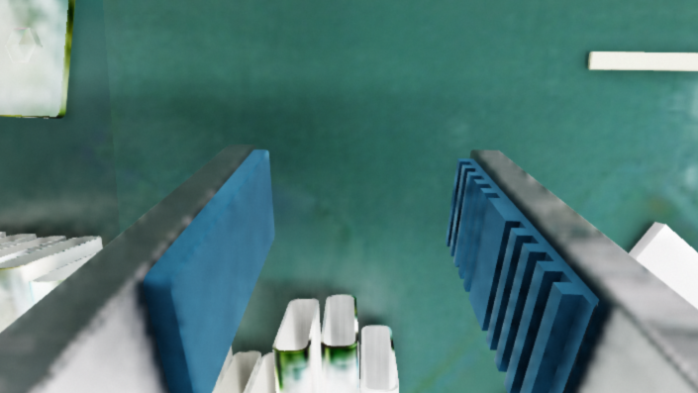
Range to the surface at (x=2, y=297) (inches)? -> approximately 4.4 inches
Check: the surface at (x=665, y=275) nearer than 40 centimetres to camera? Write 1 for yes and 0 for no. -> 1
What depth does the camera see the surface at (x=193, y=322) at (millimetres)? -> approximately 43 millimetres
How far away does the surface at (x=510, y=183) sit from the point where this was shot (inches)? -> approximately 2.4 inches
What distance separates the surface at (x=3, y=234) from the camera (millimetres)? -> approximately 147 millimetres
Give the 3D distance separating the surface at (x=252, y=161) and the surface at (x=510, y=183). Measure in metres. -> approximately 0.046 metres
